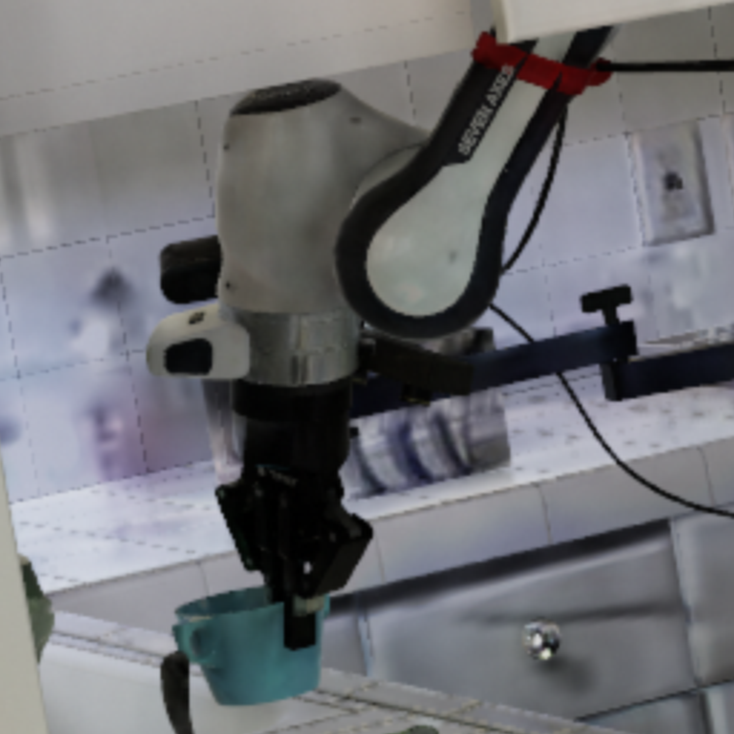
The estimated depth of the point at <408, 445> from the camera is 15ft.
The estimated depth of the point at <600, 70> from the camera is 10ft.
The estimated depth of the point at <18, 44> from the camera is 8ft.
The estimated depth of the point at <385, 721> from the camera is 12ft.
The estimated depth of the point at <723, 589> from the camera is 15ft.
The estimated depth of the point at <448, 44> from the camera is 8ft.
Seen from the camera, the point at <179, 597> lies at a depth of 14ft.
